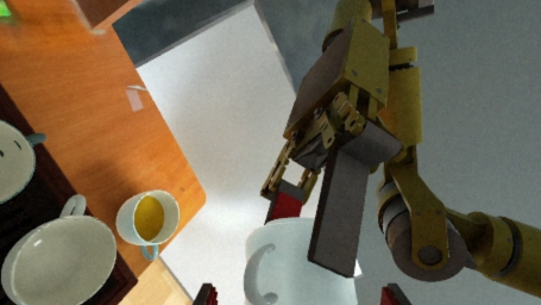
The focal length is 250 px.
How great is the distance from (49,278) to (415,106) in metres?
0.420

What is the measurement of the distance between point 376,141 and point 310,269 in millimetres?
70

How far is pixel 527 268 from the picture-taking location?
27.8cm

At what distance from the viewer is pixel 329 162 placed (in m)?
0.142

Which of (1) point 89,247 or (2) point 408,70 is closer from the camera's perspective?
(1) point 89,247

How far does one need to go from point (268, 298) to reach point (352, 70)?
0.149m

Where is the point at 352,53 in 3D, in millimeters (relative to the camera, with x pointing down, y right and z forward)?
(-76, 64, 184)

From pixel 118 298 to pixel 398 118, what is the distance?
0.375 meters

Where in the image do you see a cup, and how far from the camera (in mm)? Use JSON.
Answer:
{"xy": [156, 216], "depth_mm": 335}

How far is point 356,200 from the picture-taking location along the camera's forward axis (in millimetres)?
133

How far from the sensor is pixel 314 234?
12.1 centimetres

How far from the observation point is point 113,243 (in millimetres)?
224

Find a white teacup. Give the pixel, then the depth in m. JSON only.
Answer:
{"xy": [276, 267], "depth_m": 0.123}

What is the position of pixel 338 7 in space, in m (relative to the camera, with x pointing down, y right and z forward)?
(-0.175, 0.085, 0.292)

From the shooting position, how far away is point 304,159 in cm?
20.1

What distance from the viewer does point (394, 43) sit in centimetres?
31.3

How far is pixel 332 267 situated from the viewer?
11.4cm

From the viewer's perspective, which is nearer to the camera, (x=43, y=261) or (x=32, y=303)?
(x=32, y=303)

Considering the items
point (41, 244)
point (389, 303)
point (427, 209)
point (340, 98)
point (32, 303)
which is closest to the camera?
point (389, 303)
